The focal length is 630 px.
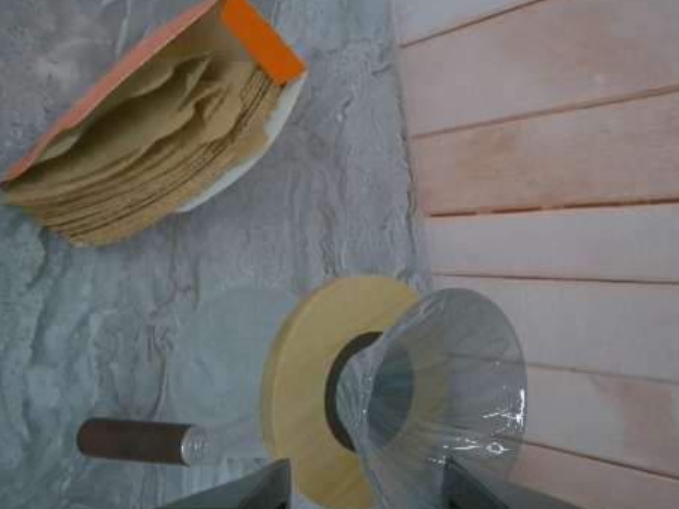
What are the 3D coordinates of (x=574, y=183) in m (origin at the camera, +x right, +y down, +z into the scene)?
(0.159, -0.048, 0.420)

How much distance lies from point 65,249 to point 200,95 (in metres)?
0.12

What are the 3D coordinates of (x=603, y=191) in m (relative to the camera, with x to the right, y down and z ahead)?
(0.173, -0.042, 0.407)

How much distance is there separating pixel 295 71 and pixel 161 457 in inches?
7.53

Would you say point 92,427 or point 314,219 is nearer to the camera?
point 92,427

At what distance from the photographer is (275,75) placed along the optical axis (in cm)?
29.9

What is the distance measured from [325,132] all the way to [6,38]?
0.21 meters

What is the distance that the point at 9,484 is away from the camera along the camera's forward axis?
0.32m

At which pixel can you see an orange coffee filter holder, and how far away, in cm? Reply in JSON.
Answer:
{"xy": [212, 26], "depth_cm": 30.6}

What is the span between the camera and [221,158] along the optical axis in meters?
0.30

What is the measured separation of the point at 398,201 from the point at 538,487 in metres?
0.25

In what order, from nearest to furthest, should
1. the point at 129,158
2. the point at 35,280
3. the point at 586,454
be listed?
1. the point at 129,158
2. the point at 35,280
3. the point at 586,454

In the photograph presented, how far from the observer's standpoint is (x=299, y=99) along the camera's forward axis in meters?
0.44

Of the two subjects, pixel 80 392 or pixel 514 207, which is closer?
pixel 80 392

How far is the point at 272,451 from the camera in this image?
0.29 meters

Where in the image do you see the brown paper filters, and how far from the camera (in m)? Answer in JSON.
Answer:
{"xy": [203, 99], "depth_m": 0.301}

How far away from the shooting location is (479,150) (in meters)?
0.47

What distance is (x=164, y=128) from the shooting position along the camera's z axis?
286 millimetres

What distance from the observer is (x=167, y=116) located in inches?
11.30
